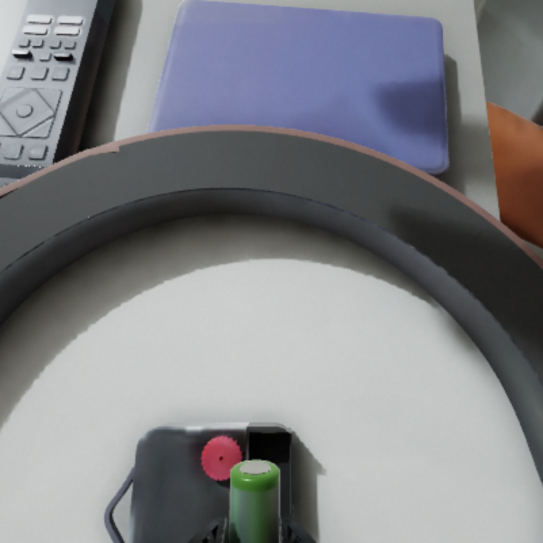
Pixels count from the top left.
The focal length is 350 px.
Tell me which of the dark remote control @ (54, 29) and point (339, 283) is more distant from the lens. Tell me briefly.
The dark remote control @ (54, 29), I'd say.
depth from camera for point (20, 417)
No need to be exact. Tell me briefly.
14 centimeters from the camera.
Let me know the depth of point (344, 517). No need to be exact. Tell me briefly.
Roughly 13 centimeters from the viewpoint.
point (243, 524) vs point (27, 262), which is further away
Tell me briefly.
Point (27, 262), I'd say.
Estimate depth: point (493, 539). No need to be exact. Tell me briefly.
Depth: 13 centimeters.
